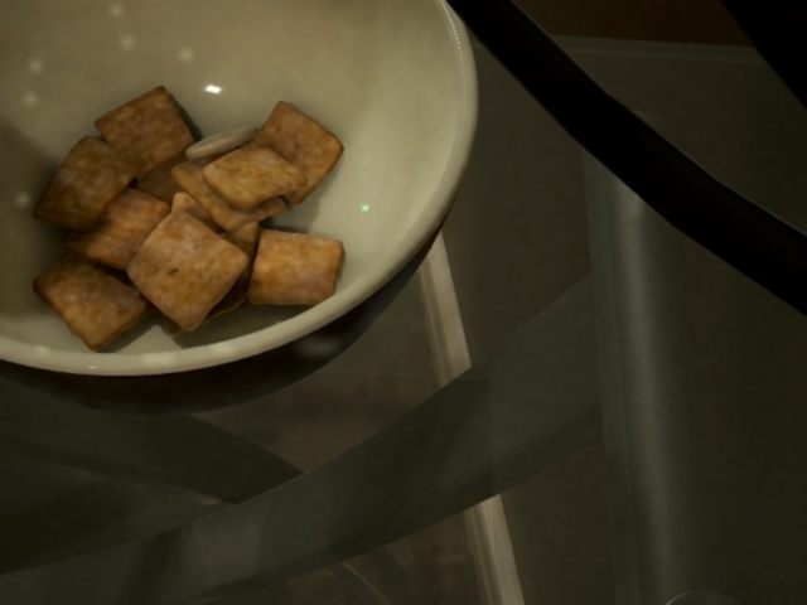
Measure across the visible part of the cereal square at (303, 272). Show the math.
Real size ≈ 1.8 cm
Edge pixels: (253, 264), (337, 278)
Size in the image = √((337 - 253)² + (278 - 264)²) = 85 px
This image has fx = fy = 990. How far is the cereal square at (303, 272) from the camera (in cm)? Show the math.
Distance from the camera = focal length × real size / size in the image = 990 × 1.8 / 85 = 21.0 cm
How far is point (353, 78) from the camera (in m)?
0.218
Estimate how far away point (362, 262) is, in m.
0.210
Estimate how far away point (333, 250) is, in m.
0.213
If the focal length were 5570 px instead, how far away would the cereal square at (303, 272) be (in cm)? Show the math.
Distance from the camera = focal length × real size / size in the image = 5570 × 1.8 / 85 = 118.0 cm
